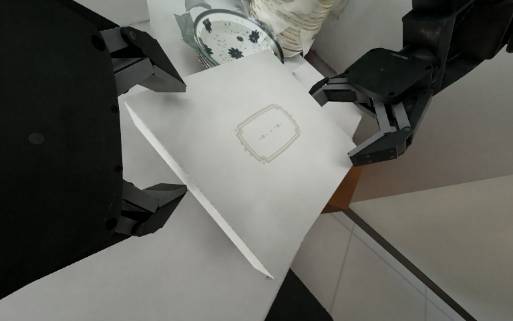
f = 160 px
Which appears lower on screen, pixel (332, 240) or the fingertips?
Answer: In the picture, pixel (332, 240) appears lower than the fingertips.
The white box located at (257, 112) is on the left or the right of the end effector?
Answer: Pretty sure it's right.
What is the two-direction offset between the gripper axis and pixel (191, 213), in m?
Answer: Move the gripper 0.028 m left and 0.105 m down.
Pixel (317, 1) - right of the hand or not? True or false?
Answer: True
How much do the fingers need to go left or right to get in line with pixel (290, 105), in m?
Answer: Approximately 0.110 m right.
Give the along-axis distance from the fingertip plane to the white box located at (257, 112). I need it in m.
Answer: Close to 0.038 m.
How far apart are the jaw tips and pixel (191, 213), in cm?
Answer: It measures 12.7 cm.
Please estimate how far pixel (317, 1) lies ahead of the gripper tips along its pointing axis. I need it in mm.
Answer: 247 mm from the fingertips.
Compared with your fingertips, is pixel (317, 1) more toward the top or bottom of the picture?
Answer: Pixel (317, 1) is nearer the top of the picture than the fingertips.
